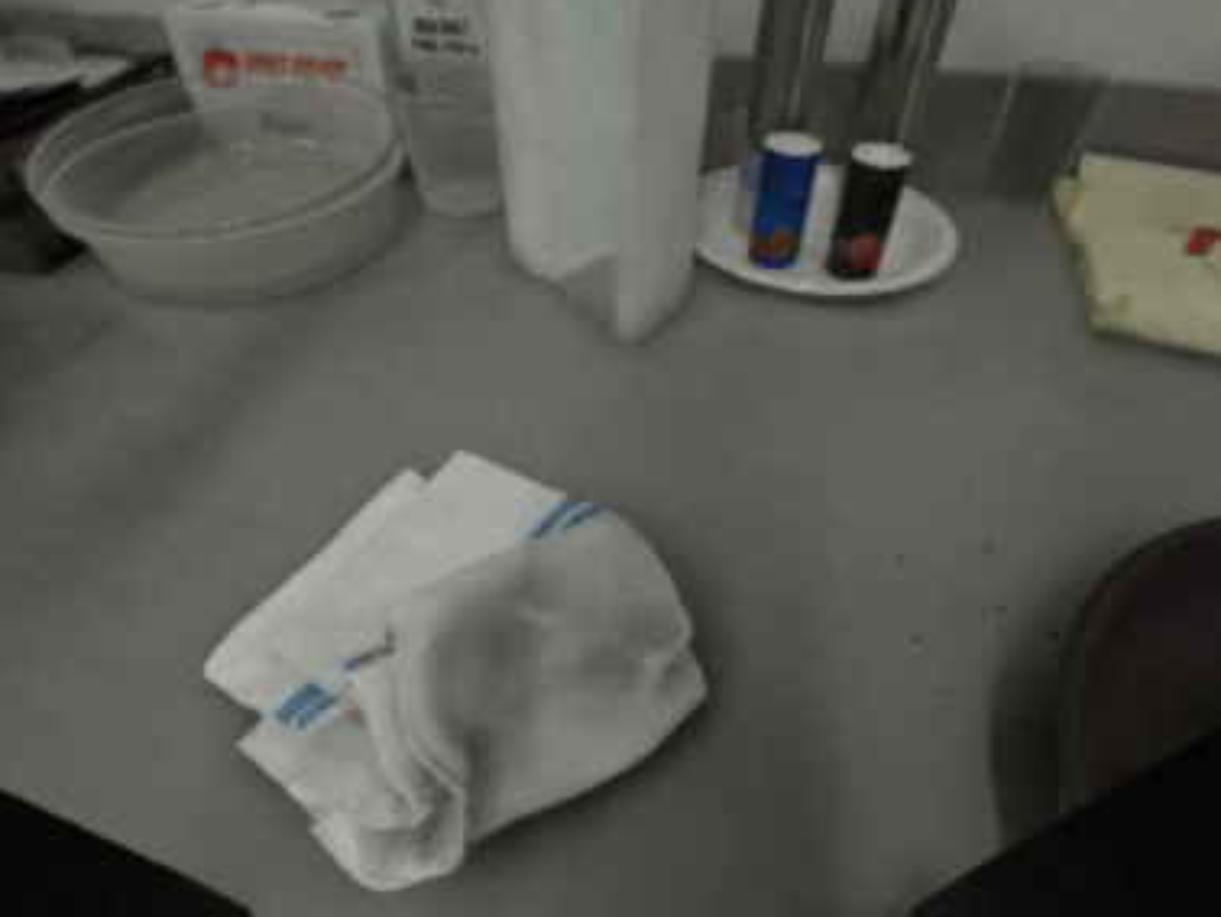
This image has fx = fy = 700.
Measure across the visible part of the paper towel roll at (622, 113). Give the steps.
True size ≈ 14.4 cm
Opposite edges: (495, 113), (706, 113)
Size in the image = 706 - 495 = 211 px
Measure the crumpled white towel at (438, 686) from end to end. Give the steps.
True size ≈ 16.2 cm
Opposite edges: (300, 803), (630, 525)
Size in the image = √((630 - 300)² + (803 - 525)²) = 431 px
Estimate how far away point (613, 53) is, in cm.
36.3
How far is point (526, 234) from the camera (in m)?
0.530
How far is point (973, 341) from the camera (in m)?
0.492
